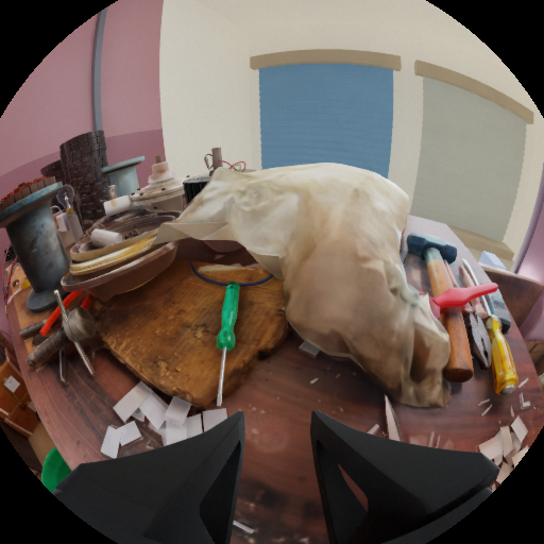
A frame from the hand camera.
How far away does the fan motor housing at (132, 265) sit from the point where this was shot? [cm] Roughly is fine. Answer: 17 centimeters.
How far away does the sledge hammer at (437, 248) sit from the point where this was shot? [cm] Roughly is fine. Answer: 28 centimeters.
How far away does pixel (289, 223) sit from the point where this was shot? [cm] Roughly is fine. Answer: 21 centimeters.
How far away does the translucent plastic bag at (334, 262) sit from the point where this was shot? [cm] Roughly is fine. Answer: 17 centimeters.
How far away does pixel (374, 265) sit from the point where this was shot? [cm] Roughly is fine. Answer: 15 centimeters.
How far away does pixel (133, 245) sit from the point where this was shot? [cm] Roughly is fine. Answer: 19 centimeters.
